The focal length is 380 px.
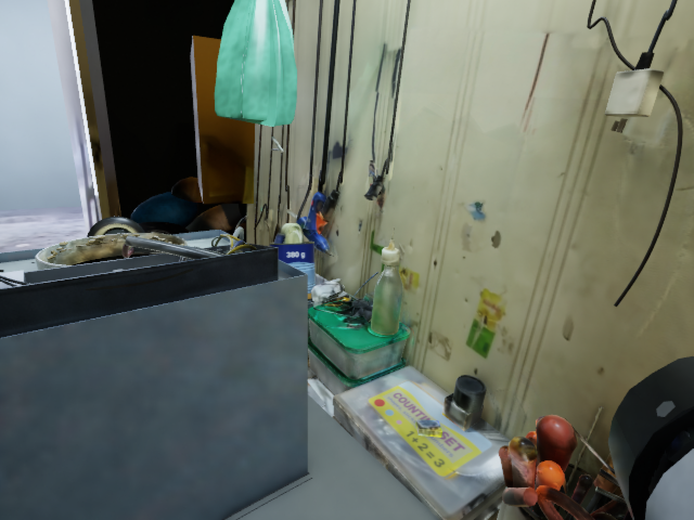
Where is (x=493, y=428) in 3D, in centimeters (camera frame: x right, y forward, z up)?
(23.4, 59.9, -26.8)

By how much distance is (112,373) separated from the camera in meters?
0.32

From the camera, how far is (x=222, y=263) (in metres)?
0.36

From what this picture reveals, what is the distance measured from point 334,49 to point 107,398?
77.9cm

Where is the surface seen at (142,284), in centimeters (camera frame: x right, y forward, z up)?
(-17.6, 32.4, -2.1)

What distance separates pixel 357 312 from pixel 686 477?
2.295ft

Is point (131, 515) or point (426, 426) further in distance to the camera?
point (426, 426)

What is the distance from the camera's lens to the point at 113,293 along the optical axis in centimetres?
31.3

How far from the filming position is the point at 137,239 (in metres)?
0.37

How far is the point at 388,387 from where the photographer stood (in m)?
0.68

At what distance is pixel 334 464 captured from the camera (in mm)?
527

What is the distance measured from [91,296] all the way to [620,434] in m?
0.35

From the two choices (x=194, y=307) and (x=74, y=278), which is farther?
(x=194, y=307)

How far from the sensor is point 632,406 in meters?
0.09

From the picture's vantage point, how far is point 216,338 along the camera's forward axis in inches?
14.81

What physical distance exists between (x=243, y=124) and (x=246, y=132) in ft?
0.09

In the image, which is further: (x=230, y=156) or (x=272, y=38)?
(x=230, y=156)
